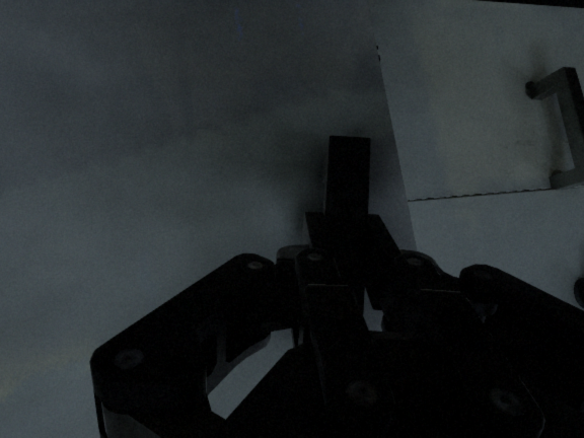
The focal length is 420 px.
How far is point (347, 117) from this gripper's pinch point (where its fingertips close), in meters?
0.060

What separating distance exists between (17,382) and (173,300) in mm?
123

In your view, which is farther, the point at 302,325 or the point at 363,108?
the point at 363,108

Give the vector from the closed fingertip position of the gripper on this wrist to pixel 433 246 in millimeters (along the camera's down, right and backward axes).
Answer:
(12, 78, -122)

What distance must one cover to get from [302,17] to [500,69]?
219mm

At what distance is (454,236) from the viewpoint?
0.304 metres

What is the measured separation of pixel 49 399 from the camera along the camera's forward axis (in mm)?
171

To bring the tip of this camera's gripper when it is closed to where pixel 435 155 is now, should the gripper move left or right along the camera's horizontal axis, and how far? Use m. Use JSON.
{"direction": "right", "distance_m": 0.085}

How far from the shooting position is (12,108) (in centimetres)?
19.1

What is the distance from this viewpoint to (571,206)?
0.344 metres

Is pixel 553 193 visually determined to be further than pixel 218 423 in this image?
Yes

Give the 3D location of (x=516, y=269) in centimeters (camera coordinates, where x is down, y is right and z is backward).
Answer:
(3.6, 16.2, -31.6)

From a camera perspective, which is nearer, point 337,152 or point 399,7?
point 337,152

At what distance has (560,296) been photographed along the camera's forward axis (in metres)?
0.323

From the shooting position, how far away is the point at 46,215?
0.184 m

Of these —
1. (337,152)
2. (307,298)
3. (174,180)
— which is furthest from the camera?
(174,180)

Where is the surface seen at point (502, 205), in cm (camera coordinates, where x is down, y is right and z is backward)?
(-1.0, 15.6, -32.3)

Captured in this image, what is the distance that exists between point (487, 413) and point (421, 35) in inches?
12.55

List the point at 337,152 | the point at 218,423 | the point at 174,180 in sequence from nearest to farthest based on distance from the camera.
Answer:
the point at 218,423
the point at 337,152
the point at 174,180

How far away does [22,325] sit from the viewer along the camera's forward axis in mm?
175

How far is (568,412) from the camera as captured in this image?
0.280ft

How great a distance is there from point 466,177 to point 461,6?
0.480ft

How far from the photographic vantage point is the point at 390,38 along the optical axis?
1.058 feet

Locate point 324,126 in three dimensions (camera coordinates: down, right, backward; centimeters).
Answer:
(-4.4, 1.5, -19.8)

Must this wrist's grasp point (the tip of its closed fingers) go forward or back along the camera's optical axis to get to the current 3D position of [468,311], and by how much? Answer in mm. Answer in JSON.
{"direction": "back", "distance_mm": 74}

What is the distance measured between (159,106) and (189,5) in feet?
0.180
